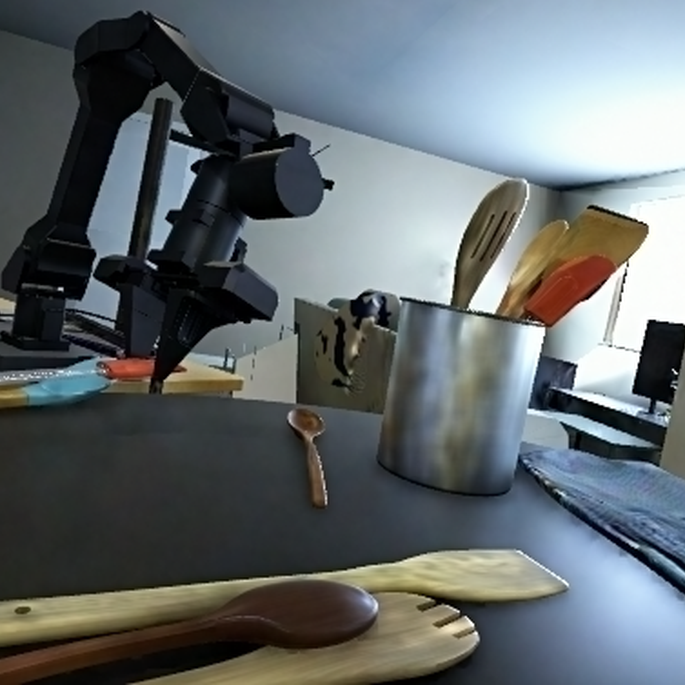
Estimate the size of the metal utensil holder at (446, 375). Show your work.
Physical size ≈ 15.7 cm
Edges: (438, 490), (473, 309)
Size in pixels = √((473 − 438)² + (490 − 309)²) = 184 px
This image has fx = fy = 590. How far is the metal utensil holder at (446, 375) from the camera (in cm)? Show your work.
Depth = focal length × physical size / size in pixels = 590 × 15.7 / 184 = 50.3 cm
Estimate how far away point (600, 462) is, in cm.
65.0
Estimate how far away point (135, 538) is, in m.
0.320
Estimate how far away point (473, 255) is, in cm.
46.5
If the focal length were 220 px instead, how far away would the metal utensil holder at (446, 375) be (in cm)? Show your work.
Depth = focal length × physical size / size in pixels = 220 × 15.7 / 184 = 18.8 cm
